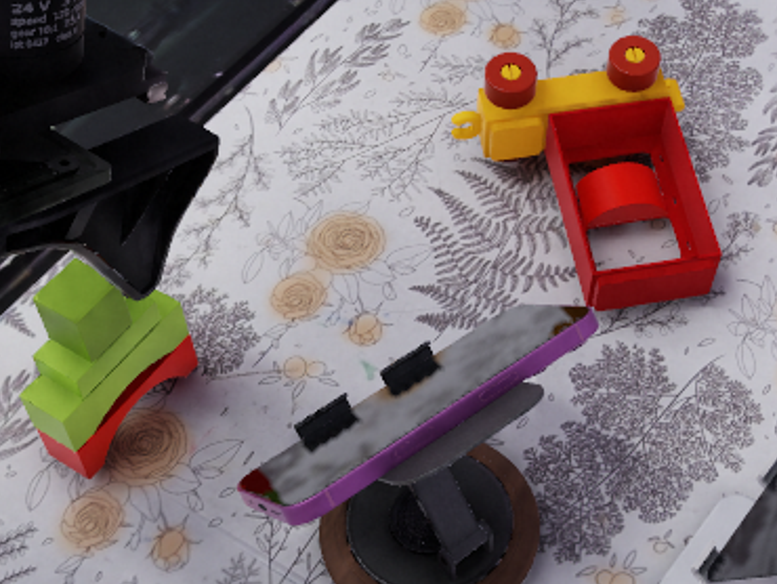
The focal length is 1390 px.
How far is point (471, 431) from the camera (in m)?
0.51
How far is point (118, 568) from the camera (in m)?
0.60
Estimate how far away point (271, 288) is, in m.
0.69
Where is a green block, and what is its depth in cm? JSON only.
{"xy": [55, 406], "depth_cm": 58.9}
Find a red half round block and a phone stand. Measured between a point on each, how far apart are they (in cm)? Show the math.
Red half round block: at (620, 183), depth: about 70.0 cm
Phone stand: at (469, 540), depth: about 57.6 cm
Offset across the image: about 17.3 cm
Depth offset = 70.0 - 57.6 = 12.4 cm
Distance = sqrt(offset across the image^2 + depth offset^2) = sqrt(17.3^2 + 12.4^2) = 21.3 cm
